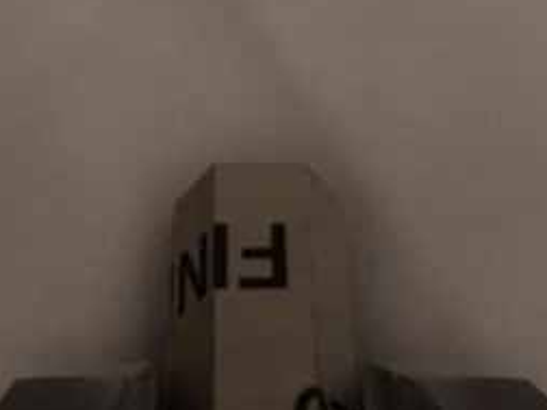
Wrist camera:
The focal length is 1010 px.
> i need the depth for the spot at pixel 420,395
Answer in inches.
3.9 in from the camera.
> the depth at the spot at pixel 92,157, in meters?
Close to 0.156 m.
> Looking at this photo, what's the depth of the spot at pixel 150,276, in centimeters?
Depth: 14.7 cm.
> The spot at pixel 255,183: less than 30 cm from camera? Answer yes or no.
yes
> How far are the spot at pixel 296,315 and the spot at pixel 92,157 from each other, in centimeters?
Estimated: 5.3 cm.
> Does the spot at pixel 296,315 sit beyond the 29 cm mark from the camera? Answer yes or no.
no
